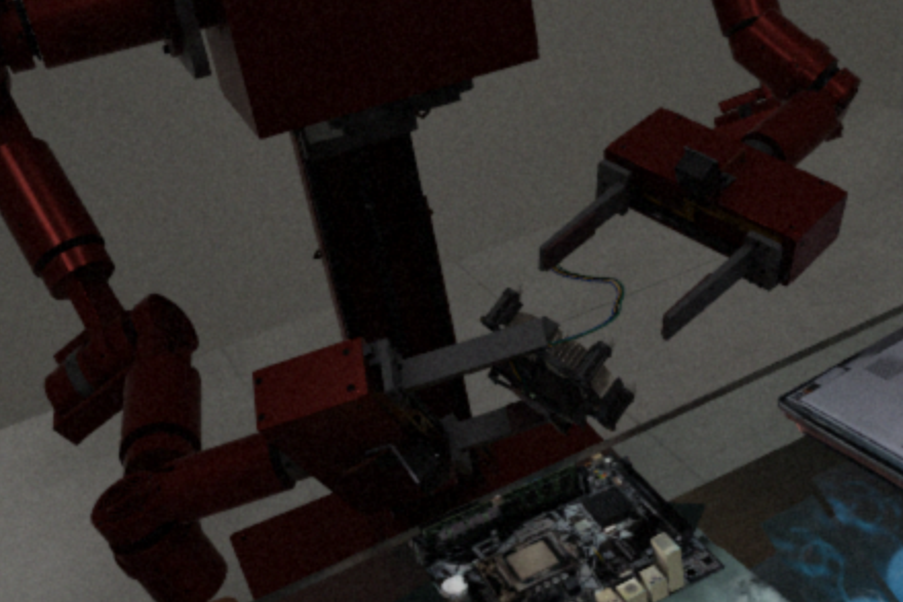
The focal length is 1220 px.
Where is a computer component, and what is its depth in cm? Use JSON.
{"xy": [569, 563], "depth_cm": 90.1}
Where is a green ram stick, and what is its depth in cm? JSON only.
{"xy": [458, 533], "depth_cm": 93.1}
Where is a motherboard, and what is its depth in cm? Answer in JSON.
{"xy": [635, 545], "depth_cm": 91.9}
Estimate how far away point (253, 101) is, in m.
1.161
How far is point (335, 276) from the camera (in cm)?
154.6
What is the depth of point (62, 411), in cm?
105.3
